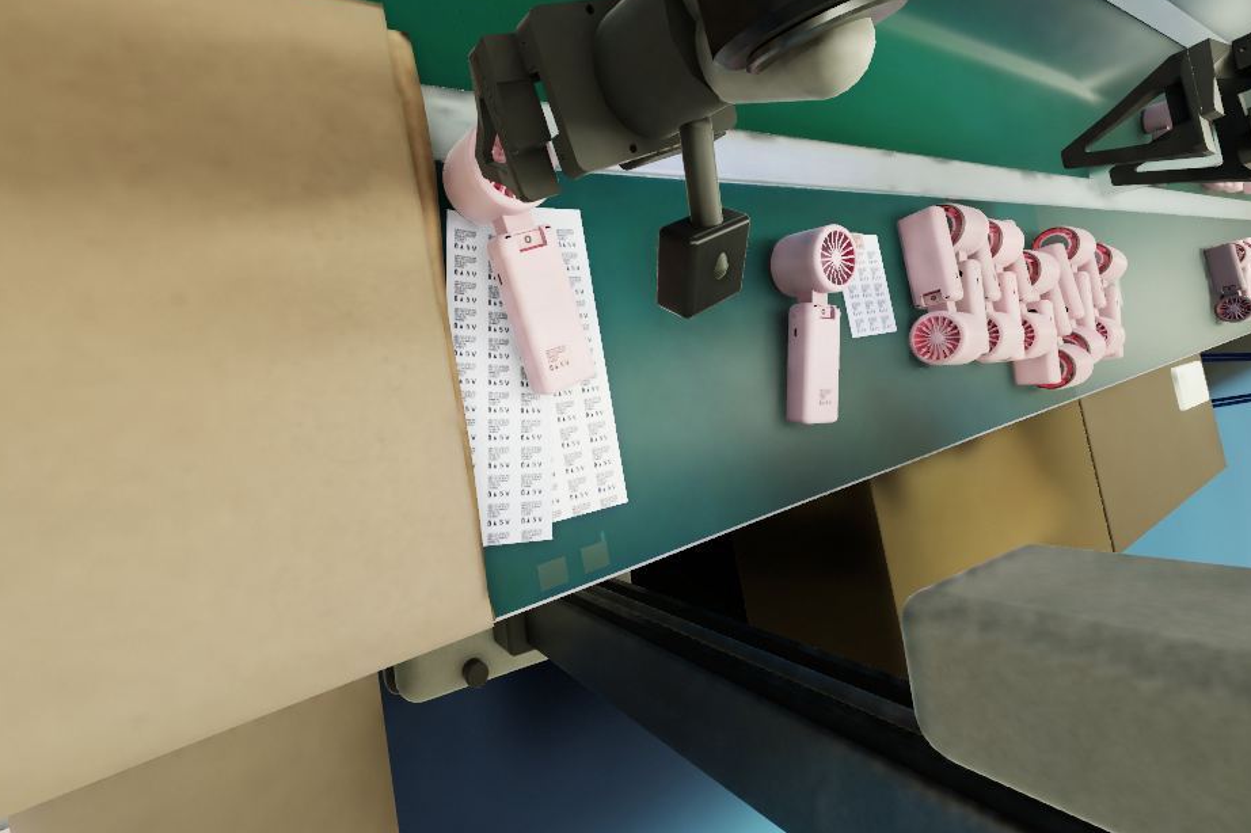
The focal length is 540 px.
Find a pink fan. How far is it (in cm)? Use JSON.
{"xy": [523, 246], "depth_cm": 35.1}
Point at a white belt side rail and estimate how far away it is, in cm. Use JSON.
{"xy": [831, 164], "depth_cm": 59.3}
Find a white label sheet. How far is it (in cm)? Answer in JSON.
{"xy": [869, 285], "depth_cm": 59.7}
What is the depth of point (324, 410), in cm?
29.2
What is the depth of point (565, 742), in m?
1.17
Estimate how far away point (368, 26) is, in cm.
33.3
